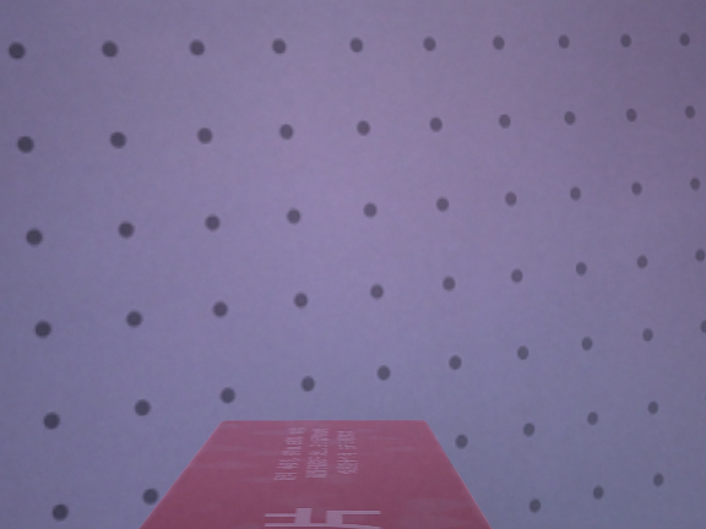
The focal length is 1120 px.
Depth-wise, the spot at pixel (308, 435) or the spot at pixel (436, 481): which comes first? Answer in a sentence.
For the spot at pixel (308, 435) versus the spot at pixel (436, 481), closer to the camera is the spot at pixel (436, 481).
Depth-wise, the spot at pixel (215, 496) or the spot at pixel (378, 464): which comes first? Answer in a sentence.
For the spot at pixel (215, 496) versus the spot at pixel (378, 464), closer to the camera is the spot at pixel (215, 496).
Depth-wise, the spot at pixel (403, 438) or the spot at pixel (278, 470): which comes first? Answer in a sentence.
For the spot at pixel (403, 438) versus the spot at pixel (278, 470), closer to the camera is the spot at pixel (278, 470).
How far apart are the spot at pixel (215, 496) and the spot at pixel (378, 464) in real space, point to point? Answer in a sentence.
The Euclidean distance from the spot at pixel (215, 496) to the spot at pixel (378, 464) measures 2.9 centimeters.
